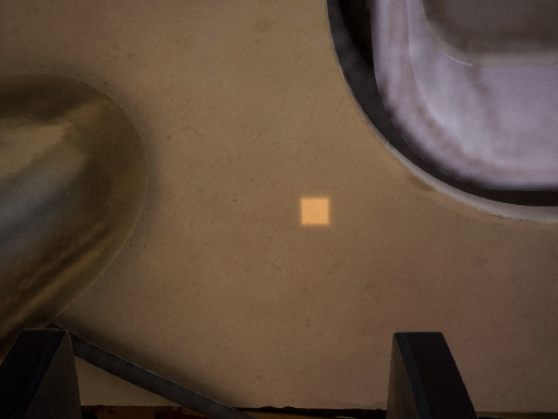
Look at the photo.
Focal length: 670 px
Compared with the spot at (287, 123), is the spot at (19, 298) closer to the camera? True or false?
Answer: true
Let me know the depth of the spot at (214, 414). I need it in m.
Answer: 0.322 m
Depth of the spot at (24, 10) from the viewer, in m?
Answer: 0.273 m
Give me the depth of the spot at (265, 144). I need it in m.
Answer: 0.286 m
From where this photo was taken, how far away is the spot at (254, 383), in m?
Answer: 0.327 m
